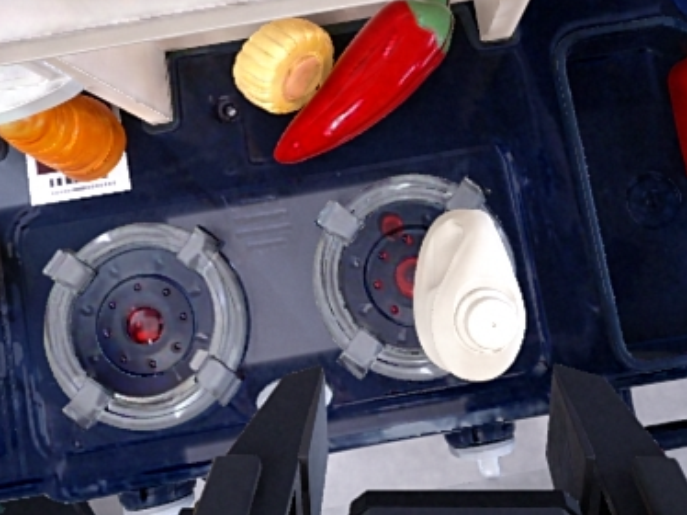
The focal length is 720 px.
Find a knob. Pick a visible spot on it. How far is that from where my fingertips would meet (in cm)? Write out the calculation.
Where the fingertips would meet: at (437, 411), depth: about 16.5 cm
Knob: at (484, 455), depth: about 28.8 cm
Ahead = object depth - fingertip depth = 28.8 - 16.5 = 12.3 cm
Right of the fingertips: about 2.5 cm
Down from the fingertips: about 5.5 cm
Distance = sqrt(ahead^2 + right^2 + down^2) = sqrt(12.3^2 + 2.5^2 + 5.5^2) = 13.7 cm
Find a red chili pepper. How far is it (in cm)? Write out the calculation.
Location: (427, 19)
Opposite edges: (341, 53), (396, 108)
Apparent size = sqrt((396 - 341)^2 + (108 - 53)^2) = 78 px
Physical size: about 3.0 cm
Distance from the camera = focal length * physical size / apparent size = 720 * 3.0 / 78 = 27.7 cm
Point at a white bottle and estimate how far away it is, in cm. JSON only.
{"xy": [478, 286], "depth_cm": 19.9}
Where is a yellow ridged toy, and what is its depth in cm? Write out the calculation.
Location: (280, 85)
Opposite edges: (256, 104), (311, 22)
Apparent size = sqrt((311 - 256)^2 + (104 - 22)^2) = 99 px
Physical size: about 3.8 cm
Distance from the camera = focal length * physical size / apparent size = 720 * 3.8 / 99 = 27.6 cm
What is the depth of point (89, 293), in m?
0.287
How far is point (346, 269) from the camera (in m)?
0.288
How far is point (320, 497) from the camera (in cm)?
15.1
